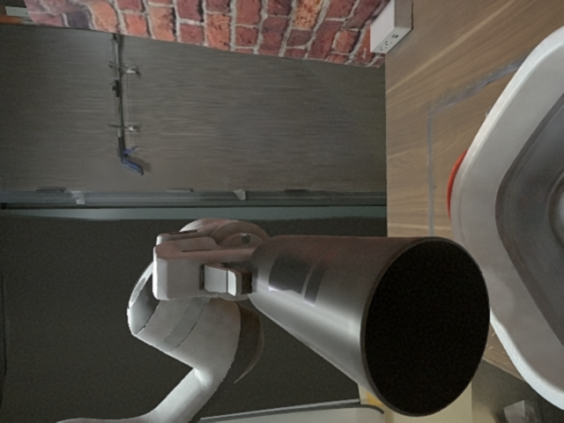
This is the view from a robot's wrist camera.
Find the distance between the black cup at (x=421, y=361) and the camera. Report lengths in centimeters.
24.1
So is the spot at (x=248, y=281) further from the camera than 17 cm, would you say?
Yes
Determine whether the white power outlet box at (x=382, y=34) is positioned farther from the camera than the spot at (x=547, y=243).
Yes
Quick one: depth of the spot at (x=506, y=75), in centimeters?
61.5
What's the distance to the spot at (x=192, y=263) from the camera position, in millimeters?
342
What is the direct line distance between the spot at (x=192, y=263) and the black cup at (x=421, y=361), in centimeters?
19.5
